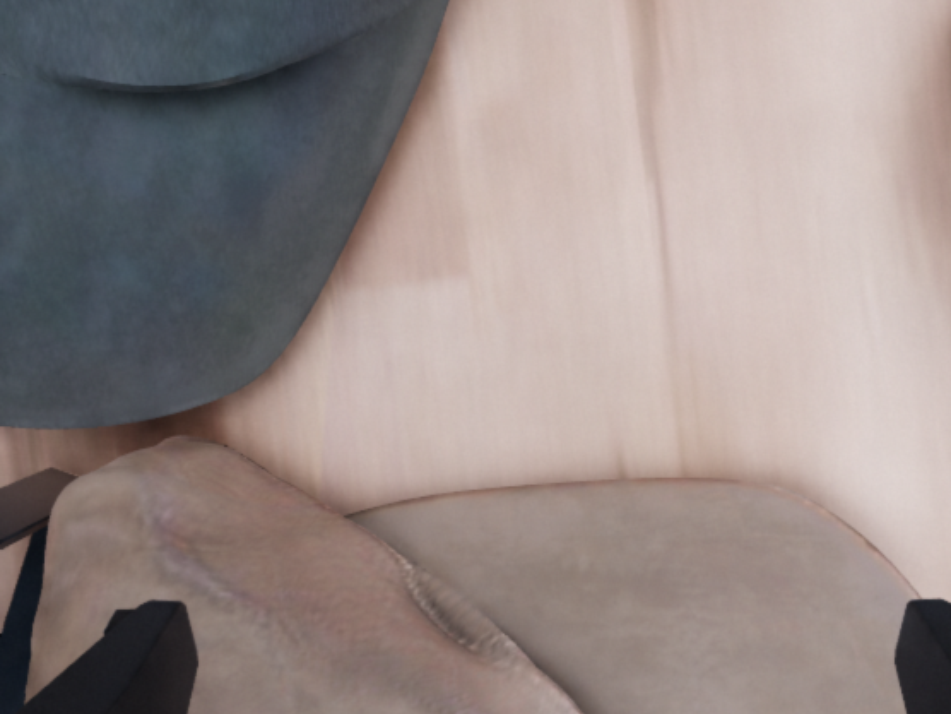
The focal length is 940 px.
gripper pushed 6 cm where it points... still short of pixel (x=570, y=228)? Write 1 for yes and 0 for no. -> 1
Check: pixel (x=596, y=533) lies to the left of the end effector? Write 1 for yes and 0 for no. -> 0
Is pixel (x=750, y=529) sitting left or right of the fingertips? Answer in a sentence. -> Horizontally, pixel (x=750, y=529) is offset from the gripper to the right.
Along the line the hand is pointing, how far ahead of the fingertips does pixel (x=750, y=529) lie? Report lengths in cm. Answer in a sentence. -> Ignoring sideways offset, pixel (x=750, y=529) is ahead of the fingertips along the approach axis by 9.1 cm.
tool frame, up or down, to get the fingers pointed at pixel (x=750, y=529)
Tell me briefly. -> It's down in the gripper's frame.
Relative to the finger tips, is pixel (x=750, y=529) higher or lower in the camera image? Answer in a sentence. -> Pixel (x=750, y=529) is higher in the camera image.
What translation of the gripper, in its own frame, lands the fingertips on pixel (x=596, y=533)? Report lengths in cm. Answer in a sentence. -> Shift 1.1 cm to the right, 6.5 cm down and 9.2 cm forward.
